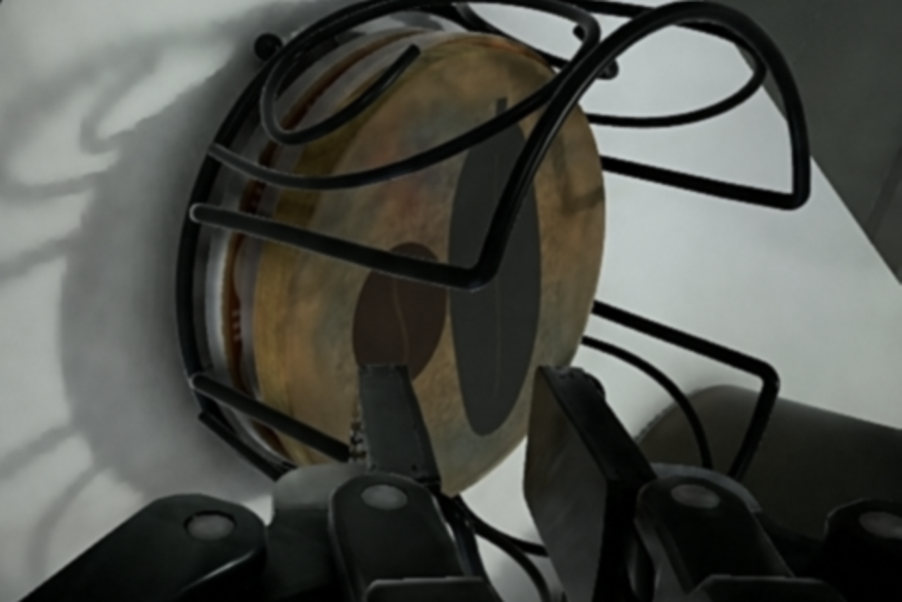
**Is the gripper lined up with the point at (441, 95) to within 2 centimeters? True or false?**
False

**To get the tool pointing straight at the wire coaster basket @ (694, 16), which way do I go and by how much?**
4.5 centimeters to the right, 5.5 centimeters up

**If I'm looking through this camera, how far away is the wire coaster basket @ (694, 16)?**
19.5 centimeters

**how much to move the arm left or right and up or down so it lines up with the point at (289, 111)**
2.3 centimeters to the left, 3.5 centimeters up

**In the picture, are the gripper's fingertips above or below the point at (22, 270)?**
Below

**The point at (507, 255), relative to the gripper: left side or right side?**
Right

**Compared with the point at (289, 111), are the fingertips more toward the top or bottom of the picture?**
Bottom

